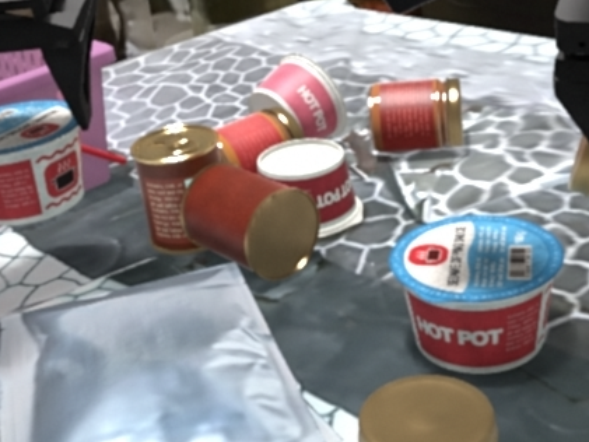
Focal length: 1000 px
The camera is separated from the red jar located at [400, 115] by 674 millimetres.
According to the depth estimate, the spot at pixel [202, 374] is 439 millimetres from the camera.
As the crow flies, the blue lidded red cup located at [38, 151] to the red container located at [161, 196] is 90 millimetres.
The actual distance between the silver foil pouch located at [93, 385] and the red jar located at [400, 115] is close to 322 millimetres.
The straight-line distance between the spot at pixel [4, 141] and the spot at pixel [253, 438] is 227 millimetres.
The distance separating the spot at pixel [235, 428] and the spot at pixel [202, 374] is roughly 37 millimetres.
